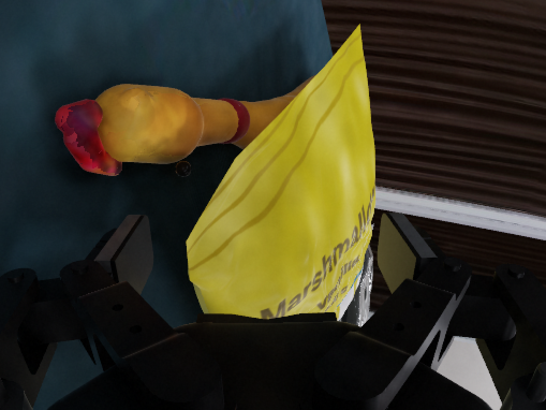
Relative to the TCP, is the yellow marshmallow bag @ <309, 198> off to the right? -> Yep
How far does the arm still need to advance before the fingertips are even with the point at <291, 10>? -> 173 millimetres
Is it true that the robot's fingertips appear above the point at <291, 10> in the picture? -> Nope
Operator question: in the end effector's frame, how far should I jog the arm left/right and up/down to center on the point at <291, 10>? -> Right 20 millimetres / up 98 millimetres
